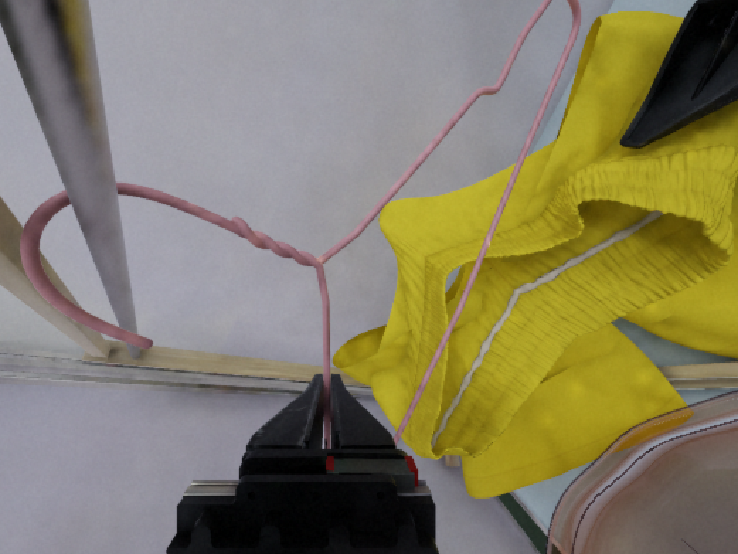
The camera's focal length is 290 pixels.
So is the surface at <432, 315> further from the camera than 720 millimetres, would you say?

Nope

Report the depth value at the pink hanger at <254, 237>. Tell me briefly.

The camera is 112 millimetres from the pink hanger at <254, 237>.

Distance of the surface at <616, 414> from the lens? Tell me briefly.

I'd estimate 370 millimetres.

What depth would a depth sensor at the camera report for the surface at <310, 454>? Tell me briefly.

It's about 100 millimetres away.

